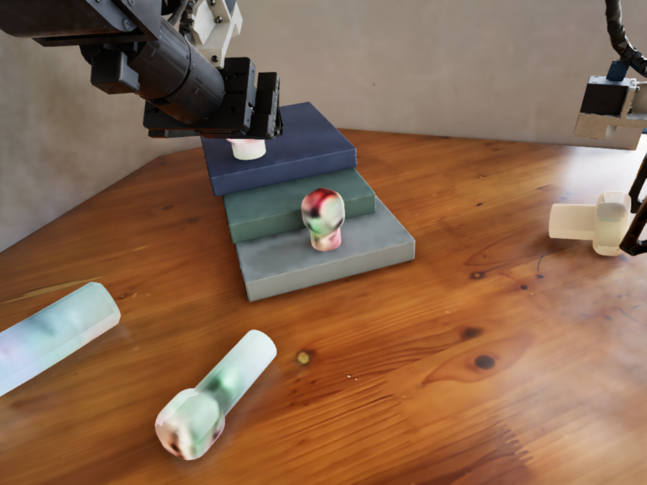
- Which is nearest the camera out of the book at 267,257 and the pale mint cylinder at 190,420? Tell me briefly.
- The pale mint cylinder, I think.
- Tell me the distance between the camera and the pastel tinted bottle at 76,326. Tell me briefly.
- Looks like 364 mm.
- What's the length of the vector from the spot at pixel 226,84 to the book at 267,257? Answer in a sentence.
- That's roughly 162 mm.
